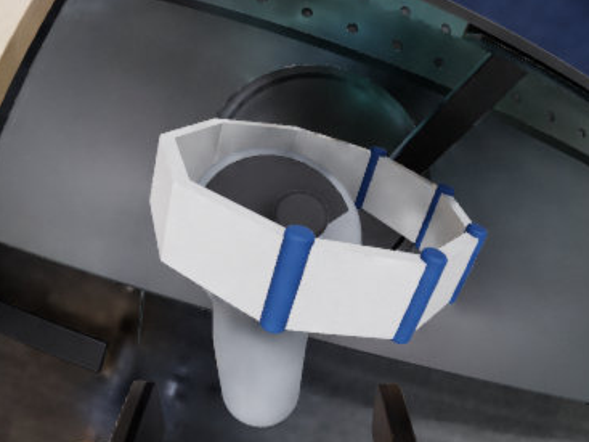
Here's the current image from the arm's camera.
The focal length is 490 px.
Please tell me if, in the camera image, the end effector must shift up or down to be aimed at the point at (464, 200). Answer: Up
Tell me the horizontal and vertical moves to align the end effector with the point at (222, 29). Answer: 29 mm to the left, 108 mm up
side-to-side offset of the point at (464, 200) from fingertips Answer: 100 mm to the right
